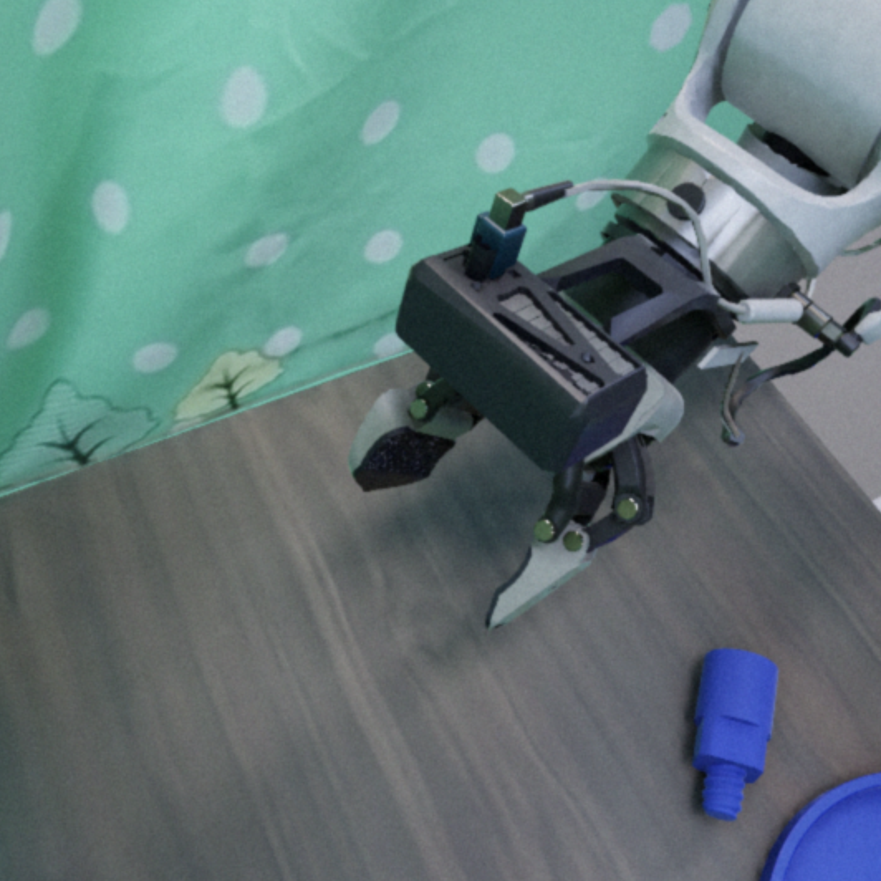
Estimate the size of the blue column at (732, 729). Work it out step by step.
Actual size ≈ 9.3 cm
Edge pixels: (721, 819), (742, 651)
Size in pixels = √((742 - 721)² + (819 - 651)²) = 169 px
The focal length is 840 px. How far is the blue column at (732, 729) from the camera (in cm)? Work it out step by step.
Depth = focal length × actual size / size in pixels = 840 × 9.3 / 169 = 46.2 cm
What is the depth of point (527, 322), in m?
0.22
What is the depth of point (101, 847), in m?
0.46
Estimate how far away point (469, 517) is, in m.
0.57
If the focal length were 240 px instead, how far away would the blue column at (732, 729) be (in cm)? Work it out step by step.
Depth = focal length × actual size / size in pixels = 240 × 9.3 / 169 = 13.2 cm
